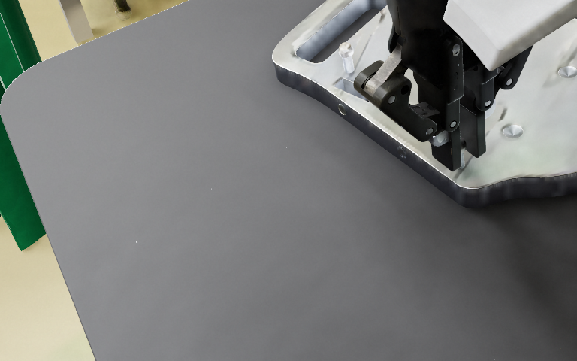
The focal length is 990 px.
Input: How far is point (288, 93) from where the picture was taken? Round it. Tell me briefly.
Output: Point (288, 93) has a depth from the camera of 0.77 m.
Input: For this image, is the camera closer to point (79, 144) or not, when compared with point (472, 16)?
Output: no
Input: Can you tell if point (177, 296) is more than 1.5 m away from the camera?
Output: no
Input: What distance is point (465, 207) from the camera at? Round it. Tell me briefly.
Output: The depth of point (465, 207) is 0.66 m.
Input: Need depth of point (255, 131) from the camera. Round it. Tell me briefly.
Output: The estimated depth of point (255, 131) from the camera is 0.74 m.
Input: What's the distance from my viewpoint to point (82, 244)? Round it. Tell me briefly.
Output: The z-distance from the camera to point (82, 244) is 0.70 m.
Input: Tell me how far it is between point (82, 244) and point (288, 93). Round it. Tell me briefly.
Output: The actual distance between point (82, 244) and point (288, 93) is close to 0.20 m.
